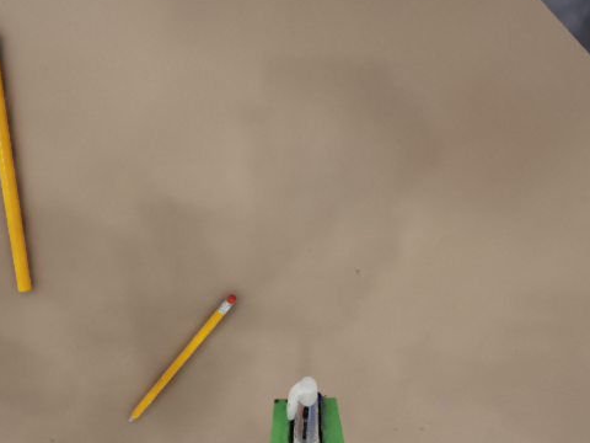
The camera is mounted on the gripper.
Q1. Can you tell how far the multicolor pen at 304,398 is from the camera?
(a) 190 mm
(b) 29 mm
(c) 102 mm
(d) 55 mm
A1. c

Q2. Looking at this photo, what's the depth of the yellow writing utensil at 145,404?
(a) 530 mm
(b) 250 mm
(c) 1124 mm
(d) 2386 mm
A2. b

Q3. When you look at this picture and think about how far things are from the camera, which would you say is nearer, point 499,416 or point 397,118?
(a) point 397,118
(b) point 499,416
A3. a

Q4. What's the distance to point 55,134 from the camera position?
(a) 181 mm
(b) 117 mm
A4. a

